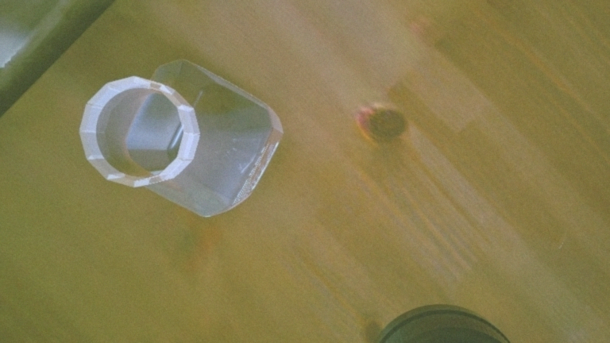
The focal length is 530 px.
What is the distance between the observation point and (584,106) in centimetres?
35.8

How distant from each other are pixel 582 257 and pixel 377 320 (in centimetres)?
14.7

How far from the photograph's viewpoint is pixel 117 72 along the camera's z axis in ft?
1.18

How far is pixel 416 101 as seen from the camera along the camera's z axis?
359mm

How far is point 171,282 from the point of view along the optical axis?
36.6 centimetres

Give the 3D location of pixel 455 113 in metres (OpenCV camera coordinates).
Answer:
(0.103, -0.040, 0.359)

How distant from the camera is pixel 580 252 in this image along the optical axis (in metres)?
0.36

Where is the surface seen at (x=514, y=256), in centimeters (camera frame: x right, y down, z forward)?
(14.4, 5.9, 36.3)

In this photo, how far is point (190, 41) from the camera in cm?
36.0

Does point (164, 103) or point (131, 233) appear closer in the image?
point (164, 103)

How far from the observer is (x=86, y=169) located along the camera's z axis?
36.4cm

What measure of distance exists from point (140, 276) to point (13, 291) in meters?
0.09

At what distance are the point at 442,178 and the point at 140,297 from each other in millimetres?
224

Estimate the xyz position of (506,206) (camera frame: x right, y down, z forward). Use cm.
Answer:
(13.8, 2.4, 36.2)

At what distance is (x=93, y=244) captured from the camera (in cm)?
36.6

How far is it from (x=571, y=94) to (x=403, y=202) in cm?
13.5

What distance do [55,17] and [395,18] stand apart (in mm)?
240

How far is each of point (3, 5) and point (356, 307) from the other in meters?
0.30

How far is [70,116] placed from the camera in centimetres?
36.2

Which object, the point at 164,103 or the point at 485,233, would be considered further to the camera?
the point at 485,233
